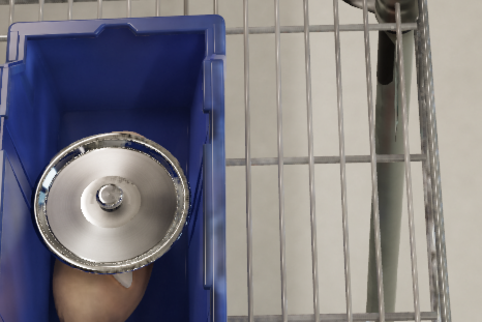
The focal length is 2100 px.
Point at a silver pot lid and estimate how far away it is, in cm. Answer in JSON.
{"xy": [122, 181], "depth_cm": 128.8}
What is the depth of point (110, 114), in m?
1.384
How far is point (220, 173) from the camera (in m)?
1.200
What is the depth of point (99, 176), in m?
1.291
